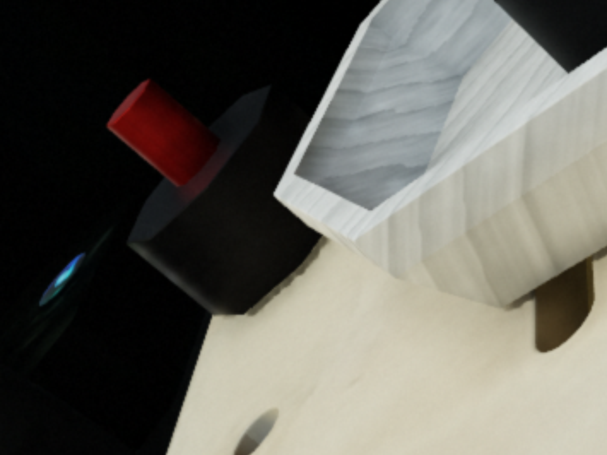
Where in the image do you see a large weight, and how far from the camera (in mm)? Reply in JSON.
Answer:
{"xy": [243, 231], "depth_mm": 225}

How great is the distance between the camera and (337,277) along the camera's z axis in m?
0.21

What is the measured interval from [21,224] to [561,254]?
49.7 centimetres

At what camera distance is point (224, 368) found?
225 millimetres

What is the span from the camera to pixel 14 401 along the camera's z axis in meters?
0.45

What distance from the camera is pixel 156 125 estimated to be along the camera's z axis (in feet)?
0.76

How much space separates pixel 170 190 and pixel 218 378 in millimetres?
33

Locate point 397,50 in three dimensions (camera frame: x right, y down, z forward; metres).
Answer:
(0.013, -0.024, 0.214)

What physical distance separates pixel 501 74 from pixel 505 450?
0.07m

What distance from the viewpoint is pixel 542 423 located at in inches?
5.48

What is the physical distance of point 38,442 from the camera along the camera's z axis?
445 millimetres

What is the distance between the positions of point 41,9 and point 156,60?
4.3 cm

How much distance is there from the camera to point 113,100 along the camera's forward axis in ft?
1.90

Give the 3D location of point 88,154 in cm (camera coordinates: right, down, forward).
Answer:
(-8.1, -2.8, 60.2)

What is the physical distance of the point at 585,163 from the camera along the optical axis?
13.9cm
